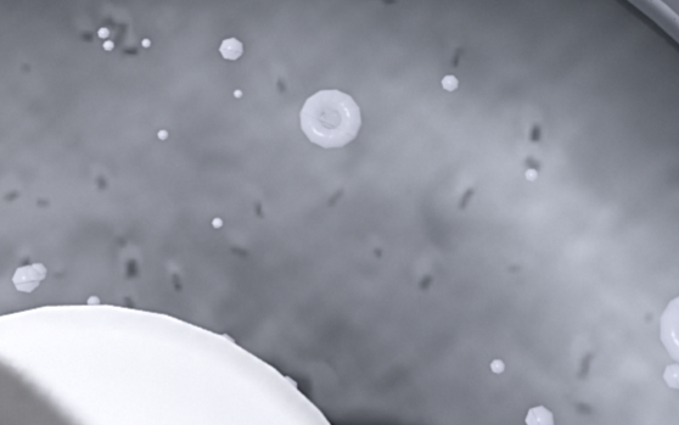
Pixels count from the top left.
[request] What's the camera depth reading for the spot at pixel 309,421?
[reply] 11.9 centimetres
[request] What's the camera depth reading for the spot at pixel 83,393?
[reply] 11.5 centimetres
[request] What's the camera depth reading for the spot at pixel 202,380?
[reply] 11.7 centimetres
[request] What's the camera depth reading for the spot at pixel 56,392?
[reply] 11.5 centimetres
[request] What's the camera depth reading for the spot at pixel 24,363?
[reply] 11.6 centimetres
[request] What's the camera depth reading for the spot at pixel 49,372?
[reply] 11.6 centimetres
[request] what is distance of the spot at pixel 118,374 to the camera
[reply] 11.6 centimetres
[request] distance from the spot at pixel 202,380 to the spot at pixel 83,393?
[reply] 1.0 centimetres
